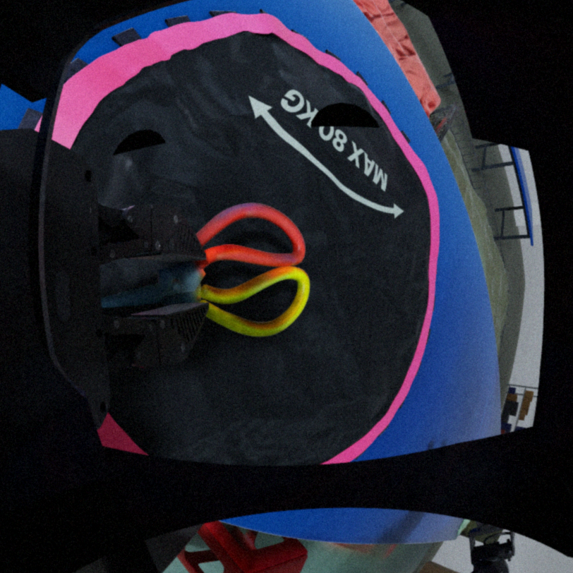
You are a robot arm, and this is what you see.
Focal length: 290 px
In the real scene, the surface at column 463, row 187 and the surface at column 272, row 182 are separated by 1.74 m, point to point.
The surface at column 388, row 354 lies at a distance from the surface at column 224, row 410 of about 0.32 m.
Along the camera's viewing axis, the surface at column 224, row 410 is 0.30 m out.
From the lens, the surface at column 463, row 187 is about 1.54 m away.
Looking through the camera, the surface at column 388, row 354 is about 0.50 m away.
